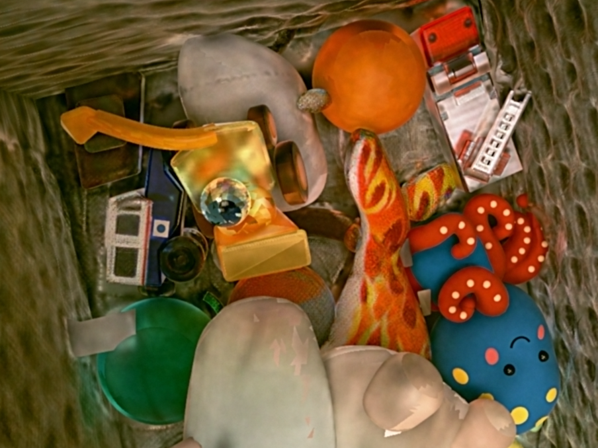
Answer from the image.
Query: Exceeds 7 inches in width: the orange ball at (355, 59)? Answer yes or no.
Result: No.
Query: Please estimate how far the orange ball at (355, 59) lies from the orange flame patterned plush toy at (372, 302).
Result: 6.4 inches.
